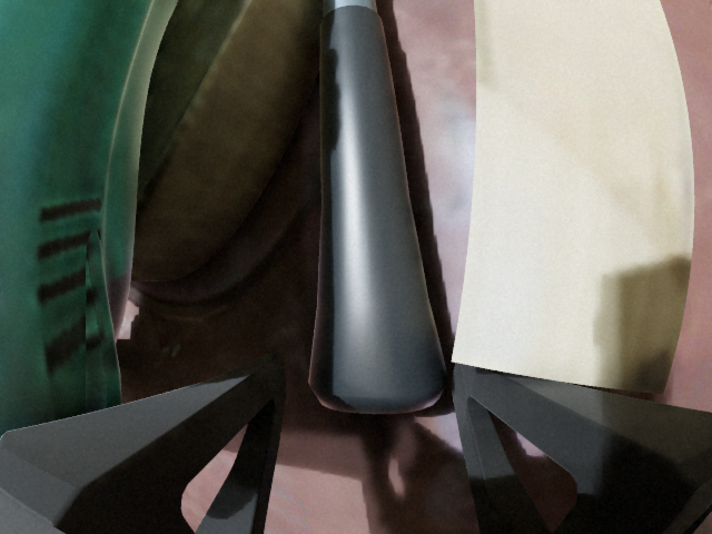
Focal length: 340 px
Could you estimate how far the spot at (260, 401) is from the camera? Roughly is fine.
~3 inches

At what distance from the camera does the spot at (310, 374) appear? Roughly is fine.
~4 inches

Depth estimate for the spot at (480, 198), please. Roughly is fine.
~2 inches

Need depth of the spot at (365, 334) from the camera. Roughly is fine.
~3 inches

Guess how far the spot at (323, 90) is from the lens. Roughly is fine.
~4 inches

